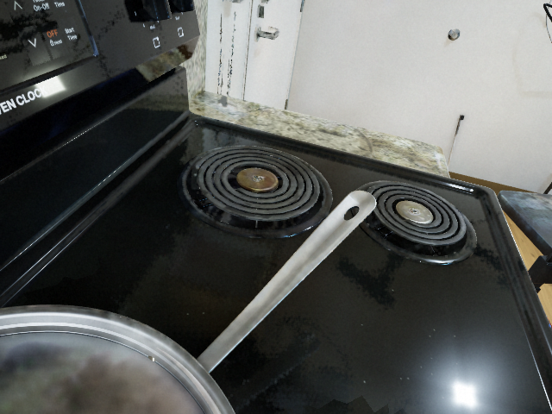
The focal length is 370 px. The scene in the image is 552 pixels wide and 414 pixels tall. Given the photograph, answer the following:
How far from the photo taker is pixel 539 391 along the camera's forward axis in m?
0.357

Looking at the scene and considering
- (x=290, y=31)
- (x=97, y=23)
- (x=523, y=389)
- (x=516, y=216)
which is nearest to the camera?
(x=523, y=389)

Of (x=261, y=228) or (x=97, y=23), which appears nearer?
(x=97, y=23)

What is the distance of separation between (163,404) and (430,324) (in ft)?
0.944

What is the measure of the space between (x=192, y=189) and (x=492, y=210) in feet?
1.532

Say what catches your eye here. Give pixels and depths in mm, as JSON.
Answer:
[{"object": "burner", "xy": [248, 181], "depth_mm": 543}, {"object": "frying pan", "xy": [291, 277], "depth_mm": 312}, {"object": "stove control panel", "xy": [18, 64], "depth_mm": 314}, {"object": "start time button", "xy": [69, 36], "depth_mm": 363}]

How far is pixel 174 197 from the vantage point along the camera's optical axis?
1.670ft

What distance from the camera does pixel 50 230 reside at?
41.4 centimetres

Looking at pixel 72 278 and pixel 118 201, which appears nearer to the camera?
pixel 72 278

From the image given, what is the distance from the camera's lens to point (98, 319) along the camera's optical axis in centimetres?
28.1

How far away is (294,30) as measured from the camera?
2.030 metres

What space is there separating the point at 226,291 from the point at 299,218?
0.628ft

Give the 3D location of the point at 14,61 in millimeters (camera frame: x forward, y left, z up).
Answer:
(310, 219, 122)

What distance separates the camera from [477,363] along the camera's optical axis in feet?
1.218

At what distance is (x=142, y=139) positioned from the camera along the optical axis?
1.858 feet

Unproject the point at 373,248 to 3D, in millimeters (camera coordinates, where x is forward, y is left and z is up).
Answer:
(486, -128, -55)

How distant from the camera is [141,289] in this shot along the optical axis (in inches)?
15.06

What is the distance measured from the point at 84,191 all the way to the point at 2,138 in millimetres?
157
